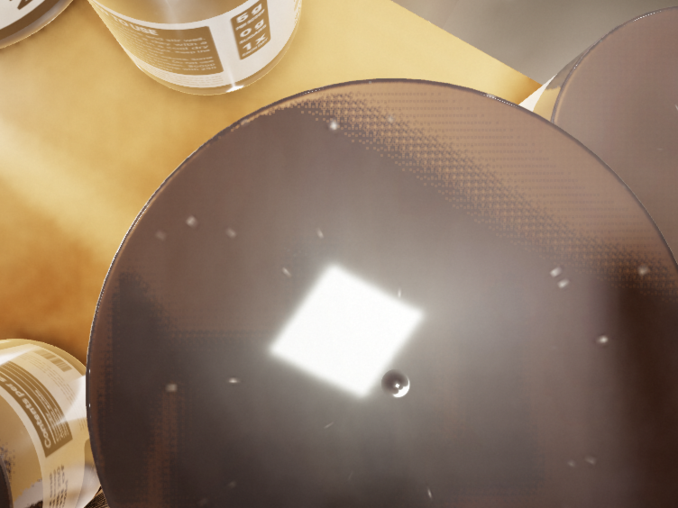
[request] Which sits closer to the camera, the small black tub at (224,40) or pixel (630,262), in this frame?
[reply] pixel (630,262)
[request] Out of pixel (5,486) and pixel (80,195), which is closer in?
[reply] pixel (5,486)
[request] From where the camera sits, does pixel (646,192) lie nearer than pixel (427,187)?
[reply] no
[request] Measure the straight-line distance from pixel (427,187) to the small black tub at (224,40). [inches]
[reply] about 5.7 inches
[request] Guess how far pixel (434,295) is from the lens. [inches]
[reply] about 5.1 inches
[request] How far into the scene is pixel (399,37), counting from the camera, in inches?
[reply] about 12.4 inches
